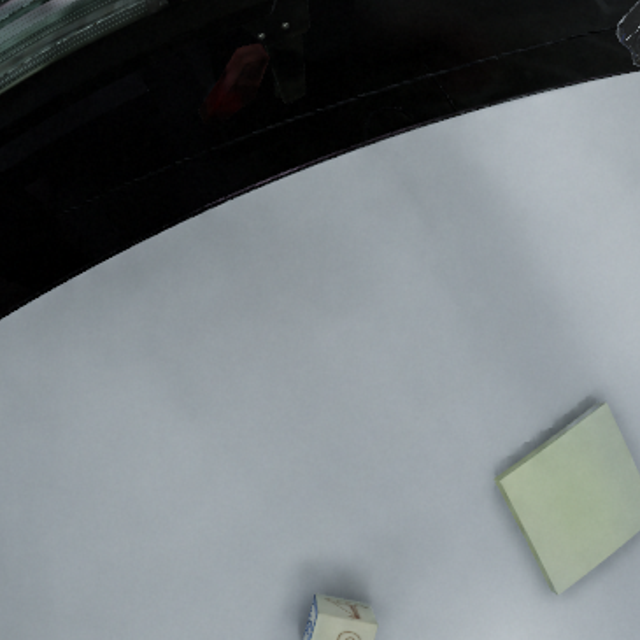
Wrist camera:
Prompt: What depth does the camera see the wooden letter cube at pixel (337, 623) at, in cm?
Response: About 21.1 cm

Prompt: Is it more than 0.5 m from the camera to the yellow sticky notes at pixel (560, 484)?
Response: Nope

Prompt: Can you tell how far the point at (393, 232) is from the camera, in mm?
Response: About 278 mm

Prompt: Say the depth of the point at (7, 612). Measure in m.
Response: About 0.228 m

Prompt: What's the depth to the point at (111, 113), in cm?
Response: About 89.7 cm

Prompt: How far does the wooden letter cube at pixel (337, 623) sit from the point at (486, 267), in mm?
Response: About 196 mm

